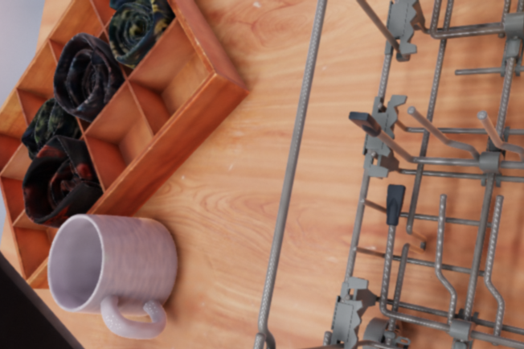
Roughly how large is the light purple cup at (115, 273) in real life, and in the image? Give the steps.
True span ~ 12.4 cm
Opposite edges: (48, 260), (173, 285)
Span in pixels = sqrt((173 - 48)**2 + (285 - 260)**2) = 127 px
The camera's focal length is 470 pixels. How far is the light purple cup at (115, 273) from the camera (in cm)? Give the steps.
Distance from the camera = focal length * true span / span in pixels = 470 * 12.4 / 127 = 45.9 cm
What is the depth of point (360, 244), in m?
0.369
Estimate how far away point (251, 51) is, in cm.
45.7
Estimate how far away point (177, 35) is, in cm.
46.5
